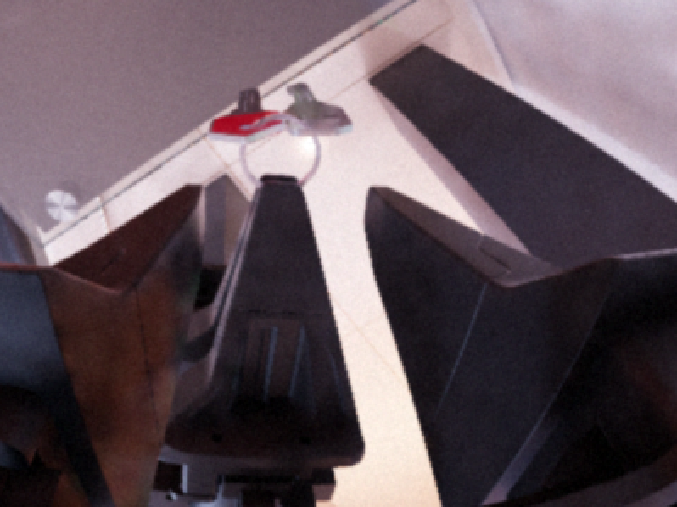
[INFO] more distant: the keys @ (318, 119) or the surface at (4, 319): The keys @ (318, 119)
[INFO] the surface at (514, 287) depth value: 6.1 centimeters
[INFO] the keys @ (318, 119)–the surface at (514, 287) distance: 8.4 centimeters
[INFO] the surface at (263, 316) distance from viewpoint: 12.8 centimeters
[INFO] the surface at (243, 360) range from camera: 13.2 centimeters
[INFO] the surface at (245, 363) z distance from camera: 13.3 centimeters
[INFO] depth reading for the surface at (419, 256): 8.6 centimeters
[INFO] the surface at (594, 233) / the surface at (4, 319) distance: 47.2 centimeters
